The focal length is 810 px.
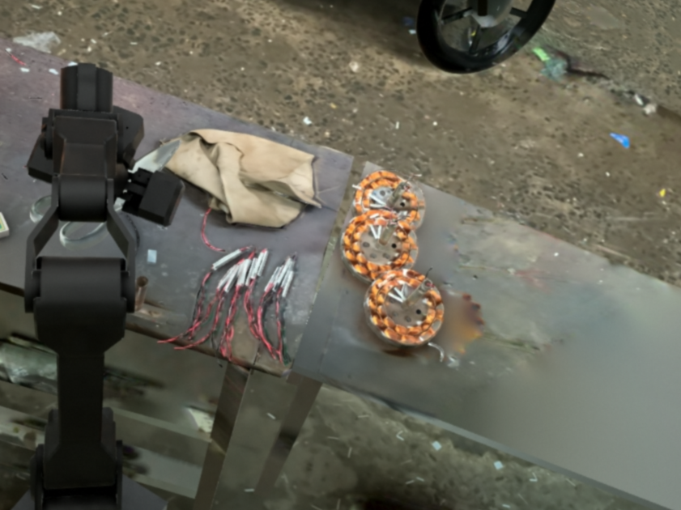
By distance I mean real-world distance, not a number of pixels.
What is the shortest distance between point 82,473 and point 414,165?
2110mm

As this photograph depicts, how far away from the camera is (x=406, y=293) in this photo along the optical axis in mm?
1217

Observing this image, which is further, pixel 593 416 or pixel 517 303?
pixel 517 303

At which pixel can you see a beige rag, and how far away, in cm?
(244,198), 121.5 cm

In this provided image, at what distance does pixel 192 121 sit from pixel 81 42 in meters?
1.597

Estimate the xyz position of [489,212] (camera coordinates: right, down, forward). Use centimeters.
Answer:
(26.5, -7.6, 143.6)

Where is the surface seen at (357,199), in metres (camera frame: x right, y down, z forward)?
(0.028, -0.090, 1.311)

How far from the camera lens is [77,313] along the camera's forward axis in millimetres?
631

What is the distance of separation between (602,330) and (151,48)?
79.10 inches

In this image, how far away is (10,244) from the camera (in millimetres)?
1114

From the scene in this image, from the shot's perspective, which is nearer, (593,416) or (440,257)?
(593,416)

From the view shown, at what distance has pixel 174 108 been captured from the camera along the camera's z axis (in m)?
1.350

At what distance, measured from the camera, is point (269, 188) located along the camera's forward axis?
1261mm

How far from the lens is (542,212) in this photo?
2807mm

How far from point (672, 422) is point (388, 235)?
536 millimetres

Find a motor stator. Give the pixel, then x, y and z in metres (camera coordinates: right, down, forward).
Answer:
[406,310], at (0.099, 0.083, 1.199)

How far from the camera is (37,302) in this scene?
0.618 meters

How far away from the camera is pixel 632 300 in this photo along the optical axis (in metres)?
1.392

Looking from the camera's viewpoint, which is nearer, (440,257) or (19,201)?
(19,201)
